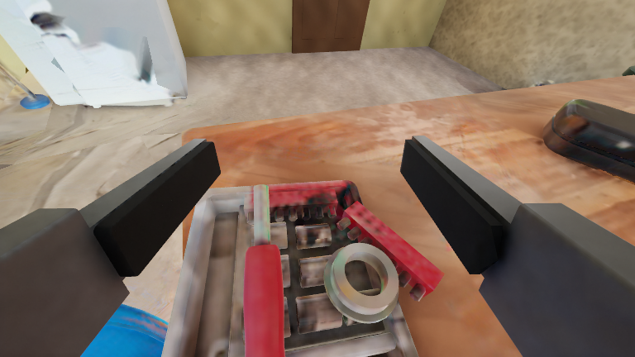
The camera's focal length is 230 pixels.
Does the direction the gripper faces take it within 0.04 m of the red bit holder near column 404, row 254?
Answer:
No.
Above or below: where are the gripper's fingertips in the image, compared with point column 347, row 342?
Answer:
Above.
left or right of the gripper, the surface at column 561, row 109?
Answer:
Right.
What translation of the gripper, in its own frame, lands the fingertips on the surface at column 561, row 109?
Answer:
Right: 0.304 m, down: 0.031 m and forward: 0.220 m.
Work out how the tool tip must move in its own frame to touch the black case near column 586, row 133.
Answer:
Right: 0.293 m, down: 0.045 m and forward: 0.171 m.
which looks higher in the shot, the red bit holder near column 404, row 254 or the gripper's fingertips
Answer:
The gripper's fingertips.
